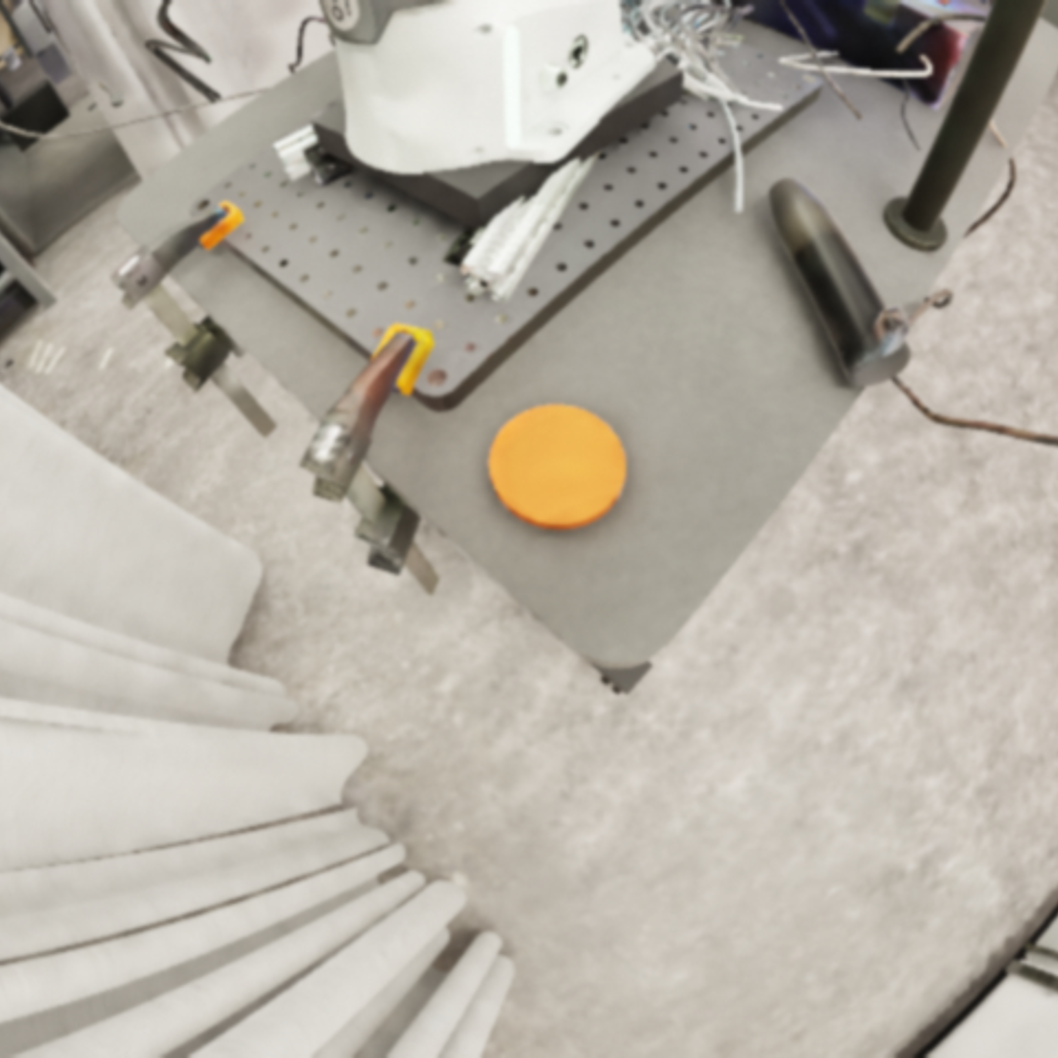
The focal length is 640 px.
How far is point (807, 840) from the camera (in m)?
1.032
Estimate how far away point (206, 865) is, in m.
0.587
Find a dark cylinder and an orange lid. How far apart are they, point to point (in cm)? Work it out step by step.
Dark cylinder: at (862, 322), depth ≈ 30.4 cm
Orange lid: at (571, 468), depth ≈ 31.6 cm
Gap in the image plane ≈ 17.8 cm
Depth gap = 31.6 - 30.4 = 1.2 cm
Distance = √(gap in the image plane² + depth gap²) = √(17.8² + 1.2²) = 17.8 cm
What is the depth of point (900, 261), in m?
0.365
